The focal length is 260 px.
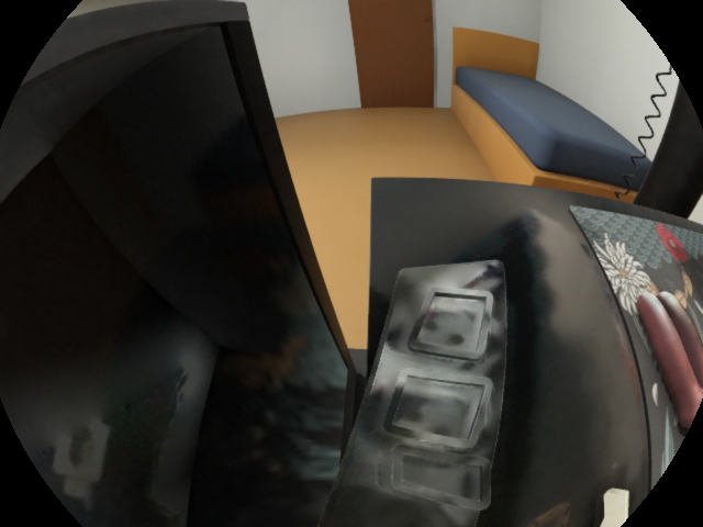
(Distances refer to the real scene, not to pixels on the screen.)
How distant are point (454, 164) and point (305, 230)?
1.723 meters

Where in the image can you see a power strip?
(383,478)

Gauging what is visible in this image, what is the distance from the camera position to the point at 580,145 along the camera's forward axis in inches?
30.02

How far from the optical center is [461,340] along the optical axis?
0.087m

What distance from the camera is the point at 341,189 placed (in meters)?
1.486

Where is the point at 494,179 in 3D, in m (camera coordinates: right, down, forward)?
(0.914, -0.536, 1.421)

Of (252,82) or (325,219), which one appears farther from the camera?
(325,219)

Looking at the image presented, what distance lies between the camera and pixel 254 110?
75mm

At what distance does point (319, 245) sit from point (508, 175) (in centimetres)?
111.7

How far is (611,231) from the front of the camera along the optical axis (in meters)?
0.135

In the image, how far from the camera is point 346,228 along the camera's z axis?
1.258 metres

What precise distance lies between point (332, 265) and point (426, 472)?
1.069 m

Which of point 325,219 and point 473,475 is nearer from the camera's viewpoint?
point 473,475

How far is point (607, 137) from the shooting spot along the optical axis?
796mm

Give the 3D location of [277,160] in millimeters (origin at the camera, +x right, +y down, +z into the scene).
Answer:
(-31, -42, 98)

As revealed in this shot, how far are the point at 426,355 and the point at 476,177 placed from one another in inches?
65.50

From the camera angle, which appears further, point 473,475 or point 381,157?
point 381,157

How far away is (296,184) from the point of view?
5.199ft
